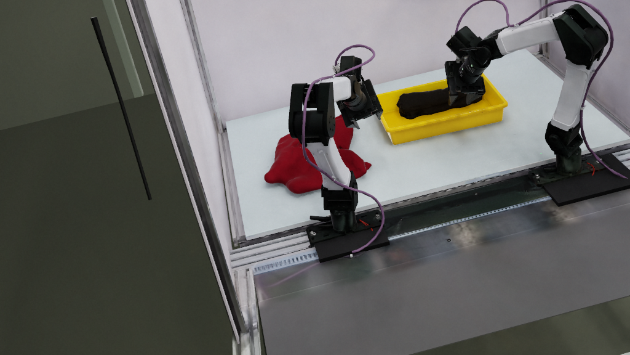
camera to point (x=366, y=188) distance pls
It's roughly 2.03m from the lens.
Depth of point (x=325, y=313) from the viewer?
About 1.64m from the camera.
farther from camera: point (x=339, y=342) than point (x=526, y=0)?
Nope
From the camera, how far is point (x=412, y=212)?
The camera is 1.90m from point (x=412, y=212).
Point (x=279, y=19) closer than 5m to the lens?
Yep
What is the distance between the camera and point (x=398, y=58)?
Close to 2.54m.
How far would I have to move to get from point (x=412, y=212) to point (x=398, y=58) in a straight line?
The distance is about 0.82m.
